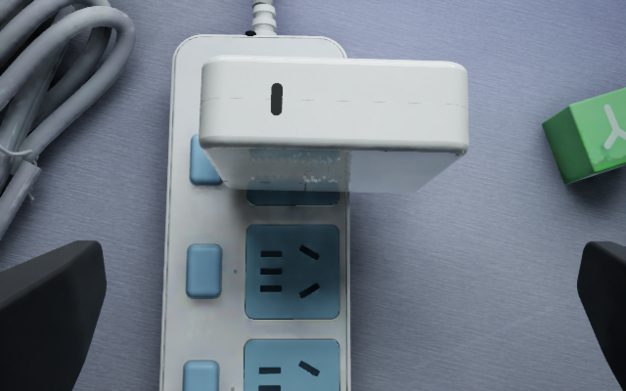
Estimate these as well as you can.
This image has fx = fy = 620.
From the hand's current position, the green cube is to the right.
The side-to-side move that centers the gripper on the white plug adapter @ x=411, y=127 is 0.8 inches right.
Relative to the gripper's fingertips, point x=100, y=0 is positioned 3.5 inches left, 1.3 inches up and 6.3 inches forward.
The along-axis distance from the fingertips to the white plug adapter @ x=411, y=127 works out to 2.2 inches.
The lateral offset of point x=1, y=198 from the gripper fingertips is 4.9 inches left.
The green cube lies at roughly 9.6 inches from the camera.
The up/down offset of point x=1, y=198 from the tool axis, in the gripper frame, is 1.5 inches down.
